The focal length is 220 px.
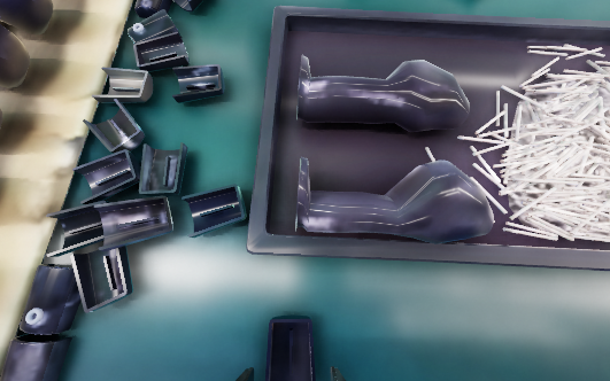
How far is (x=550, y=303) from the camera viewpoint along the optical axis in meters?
0.109

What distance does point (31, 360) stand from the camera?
0.300 ft

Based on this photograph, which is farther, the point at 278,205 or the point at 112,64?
the point at 112,64

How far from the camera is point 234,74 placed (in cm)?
14.5

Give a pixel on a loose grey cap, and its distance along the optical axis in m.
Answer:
(137,80), 0.137 m

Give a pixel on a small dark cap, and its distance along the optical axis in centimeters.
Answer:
(284, 363), 9.8 centimeters

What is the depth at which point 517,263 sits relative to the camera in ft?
0.331

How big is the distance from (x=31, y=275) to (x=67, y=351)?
4.0cm

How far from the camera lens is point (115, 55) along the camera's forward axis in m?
0.148

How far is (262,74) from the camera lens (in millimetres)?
145

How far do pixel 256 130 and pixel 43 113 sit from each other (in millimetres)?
126

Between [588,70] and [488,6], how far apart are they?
3.05 inches

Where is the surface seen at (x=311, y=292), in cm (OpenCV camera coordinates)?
(0.3, 5.0, 10.9)

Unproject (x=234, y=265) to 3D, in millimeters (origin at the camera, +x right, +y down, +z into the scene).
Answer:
(-36, 38, 112)

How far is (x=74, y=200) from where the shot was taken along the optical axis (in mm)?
120

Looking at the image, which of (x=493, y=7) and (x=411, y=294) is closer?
(x=411, y=294)

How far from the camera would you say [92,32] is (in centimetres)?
14.9

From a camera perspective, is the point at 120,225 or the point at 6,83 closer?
the point at 120,225

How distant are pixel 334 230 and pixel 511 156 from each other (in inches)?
4.28
